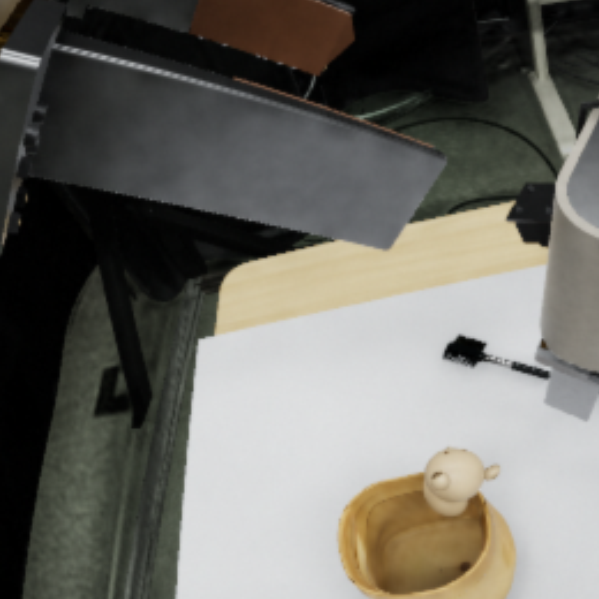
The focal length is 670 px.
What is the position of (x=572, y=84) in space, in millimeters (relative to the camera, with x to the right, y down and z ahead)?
(754, -620, 1704)

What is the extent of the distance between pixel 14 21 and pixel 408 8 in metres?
1.74

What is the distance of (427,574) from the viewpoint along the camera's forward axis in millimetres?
352

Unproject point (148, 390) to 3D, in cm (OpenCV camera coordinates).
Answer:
(-32.8, 19.3, 141.0)

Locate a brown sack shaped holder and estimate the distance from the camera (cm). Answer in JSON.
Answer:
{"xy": [431, 514], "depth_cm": 36.1}

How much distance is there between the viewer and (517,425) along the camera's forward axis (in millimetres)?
400

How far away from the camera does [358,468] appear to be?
1.384 feet

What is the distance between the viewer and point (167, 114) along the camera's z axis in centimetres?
11.6

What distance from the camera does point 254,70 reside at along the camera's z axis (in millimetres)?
1341

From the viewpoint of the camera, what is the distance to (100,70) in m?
0.11

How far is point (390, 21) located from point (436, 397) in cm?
156.4

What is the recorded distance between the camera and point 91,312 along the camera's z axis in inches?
69.39

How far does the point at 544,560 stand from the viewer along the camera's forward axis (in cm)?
33.9
